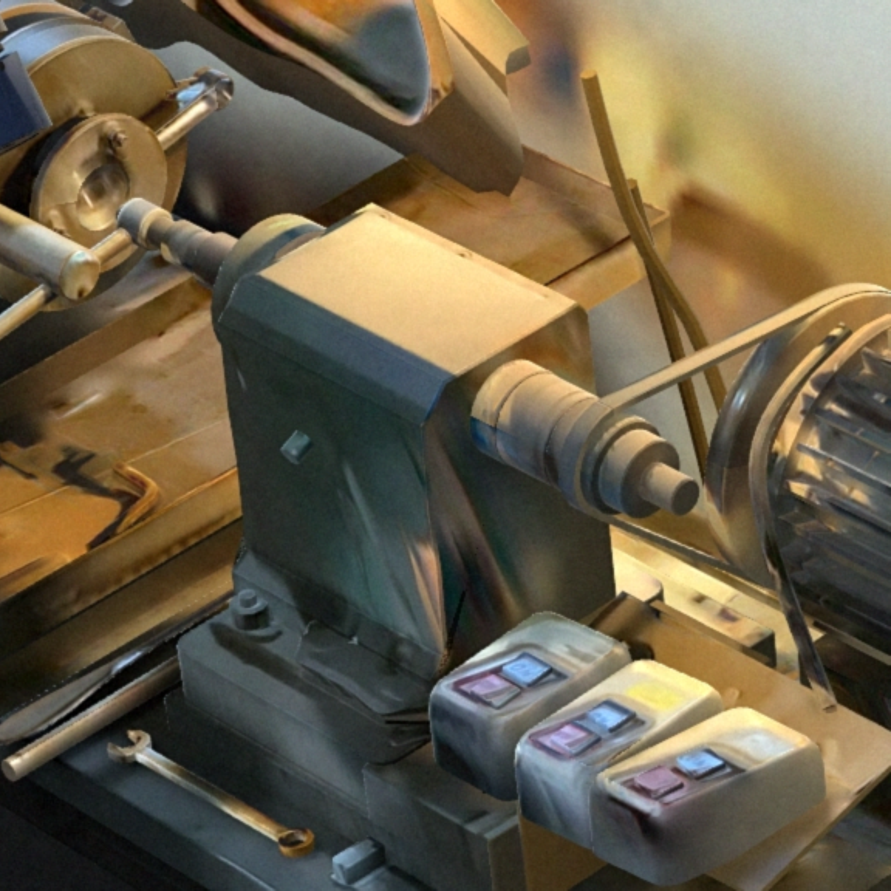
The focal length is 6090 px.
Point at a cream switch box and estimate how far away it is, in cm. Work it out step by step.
Pixel: (758, 805)
Opposite edges: (594, 852), (814, 742)
Apparent size = sqrt((814 - 594)**2 + (852 - 742)**2) = 246 px
Physical size ~ 12.3 cm
Depth = focal length * physical size / apparent size = 6090 * 12.3 / 246 = 304.5 cm
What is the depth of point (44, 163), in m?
3.414
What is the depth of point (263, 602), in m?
3.330
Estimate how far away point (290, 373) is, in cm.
323.4
